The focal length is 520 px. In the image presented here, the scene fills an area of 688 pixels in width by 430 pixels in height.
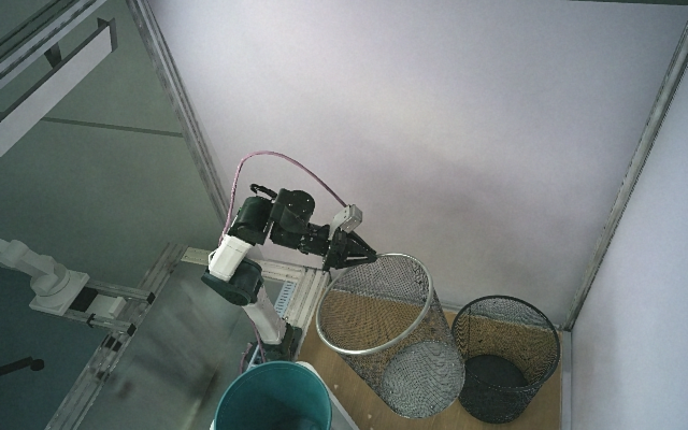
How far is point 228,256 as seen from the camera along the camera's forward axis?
42.40 inches

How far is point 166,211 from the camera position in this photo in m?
1.94

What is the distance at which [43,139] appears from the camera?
1812 mm

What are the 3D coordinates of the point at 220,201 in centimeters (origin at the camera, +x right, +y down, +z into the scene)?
(-36.0, -3.9, 150.7)

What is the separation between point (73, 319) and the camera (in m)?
1.60

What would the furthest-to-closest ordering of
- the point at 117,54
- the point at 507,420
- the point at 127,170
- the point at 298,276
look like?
the point at 127,170 > the point at 298,276 > the point at 117,54 > the point at 507,420

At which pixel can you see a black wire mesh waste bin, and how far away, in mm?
(491, 374), 1374 mm

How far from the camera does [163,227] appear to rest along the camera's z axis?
2027mm

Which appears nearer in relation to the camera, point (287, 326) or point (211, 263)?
point (211, 263)

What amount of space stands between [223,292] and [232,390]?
21.3 cm

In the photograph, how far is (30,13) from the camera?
1.39 meters

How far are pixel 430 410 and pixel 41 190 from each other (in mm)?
1819

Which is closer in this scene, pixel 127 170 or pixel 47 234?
pixel 127 170

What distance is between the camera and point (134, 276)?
8.010ft

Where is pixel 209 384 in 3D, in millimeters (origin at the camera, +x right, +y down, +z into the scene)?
(-378, 474, 1443)

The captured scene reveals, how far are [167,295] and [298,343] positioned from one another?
1.591ft

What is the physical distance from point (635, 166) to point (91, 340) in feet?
7.89

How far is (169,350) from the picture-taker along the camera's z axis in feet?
5.01
